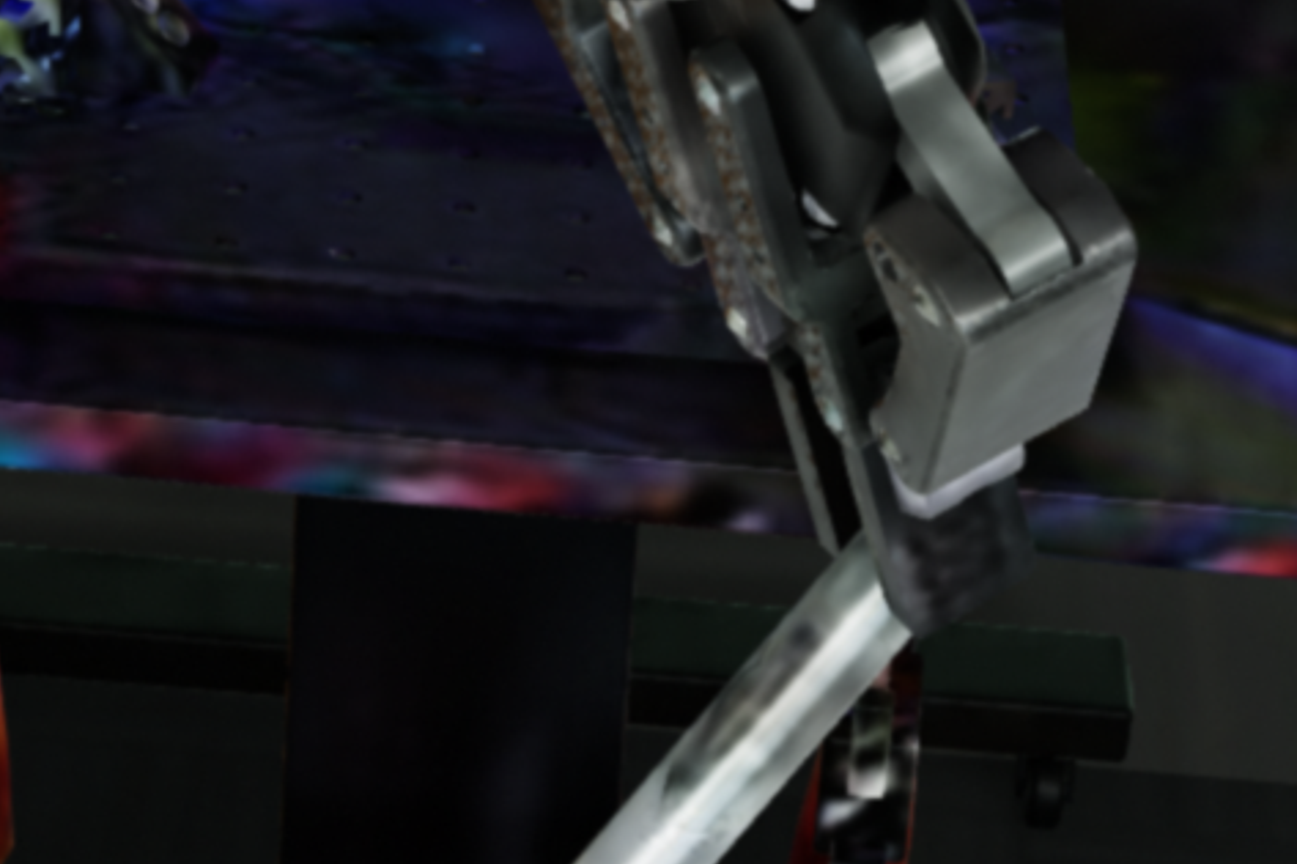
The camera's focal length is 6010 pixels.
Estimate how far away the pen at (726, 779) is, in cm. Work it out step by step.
True size ≈ 1.5 cm
Endpoints: (680, 740), (760, 808)
Size in pixels = sqrt((760 - 680)^2 + (808 - 740)^2) = 105 px
Depth = focal length * true size / size in pixels = 6010 * 1.5 / 105 = 85.9 cm
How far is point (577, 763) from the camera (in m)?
1.41
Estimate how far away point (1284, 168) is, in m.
1.42
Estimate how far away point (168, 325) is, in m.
1.30
